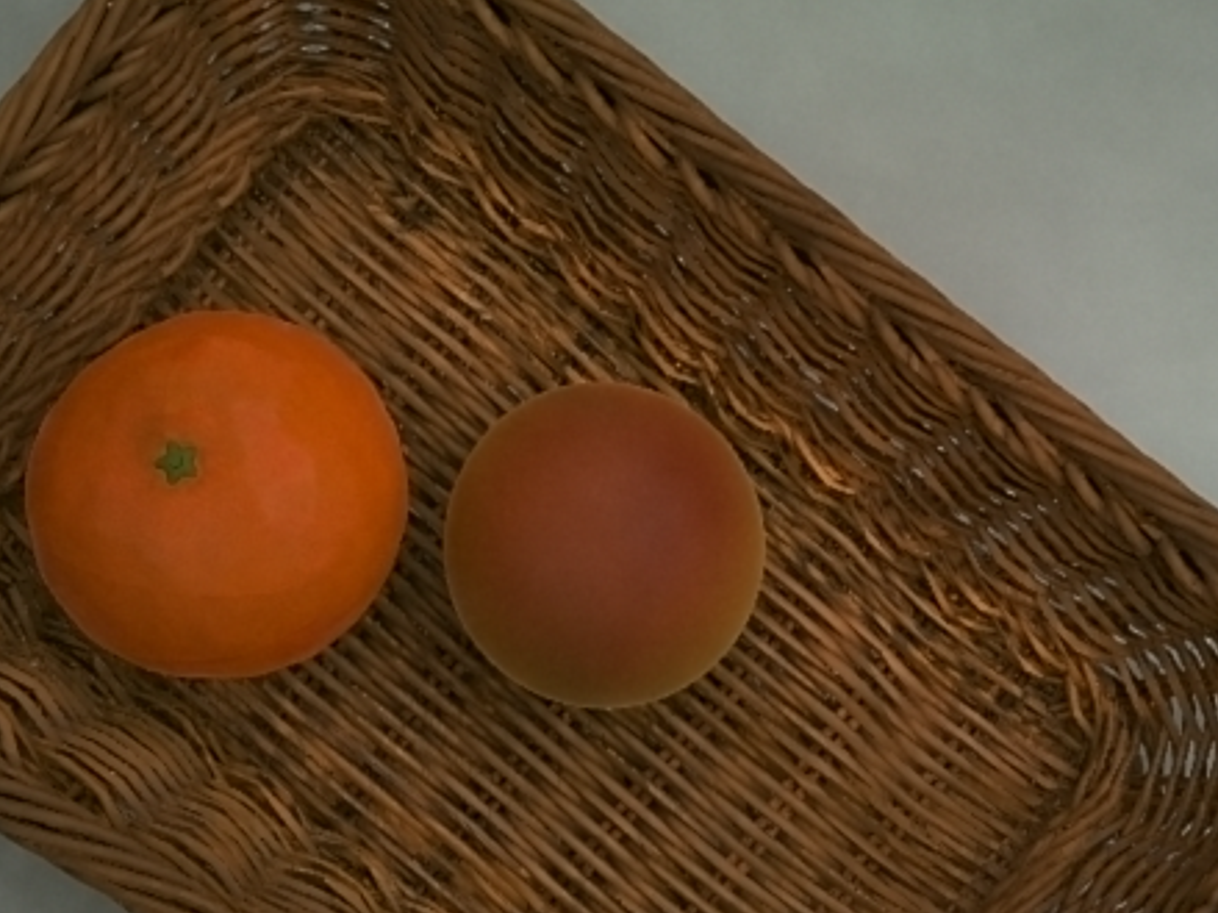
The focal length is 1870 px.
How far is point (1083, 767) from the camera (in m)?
0.423
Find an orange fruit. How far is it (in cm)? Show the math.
Location: (142, 531)
Edge pixels: (24, 493), (407, 493)
Span in the image = 407 − 24 = 383 px
Real span ≈ 7.2 cm
Distance = focal length × real span ÷ span in the image = 1870 × 7.2 ÷ 383 = 35.2 cm
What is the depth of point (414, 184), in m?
0.416
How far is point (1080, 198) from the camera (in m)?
0.453
